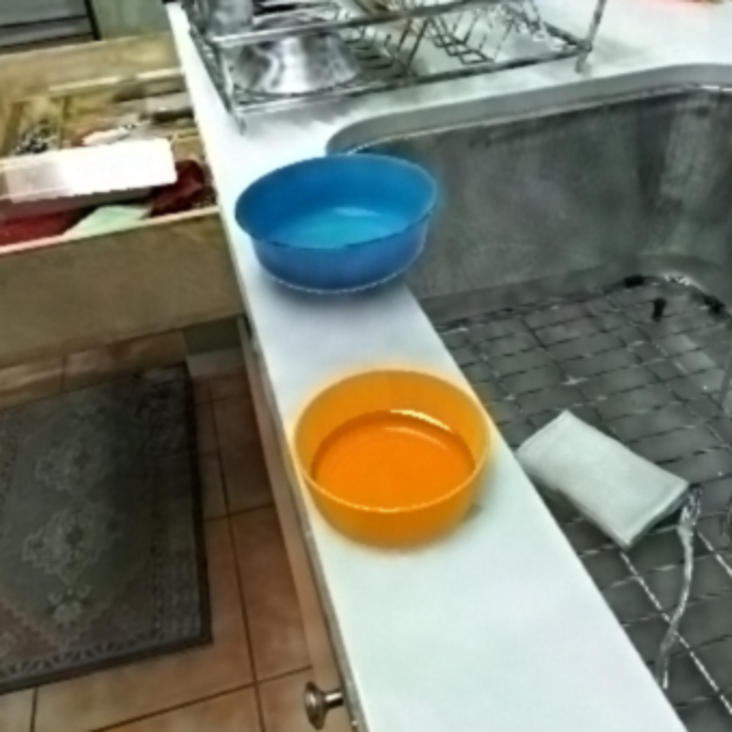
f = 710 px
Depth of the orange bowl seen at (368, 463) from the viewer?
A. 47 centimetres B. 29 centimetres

B. 29 centimetres

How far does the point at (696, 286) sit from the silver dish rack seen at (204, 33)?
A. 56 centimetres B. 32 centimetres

A. 56 centimetres

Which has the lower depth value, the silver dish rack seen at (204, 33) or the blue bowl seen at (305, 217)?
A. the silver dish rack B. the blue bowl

B. the blue bowl

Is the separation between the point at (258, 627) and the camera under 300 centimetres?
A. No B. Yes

B. Yes

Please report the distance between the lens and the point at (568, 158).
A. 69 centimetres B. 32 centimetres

A. 69 centimetres

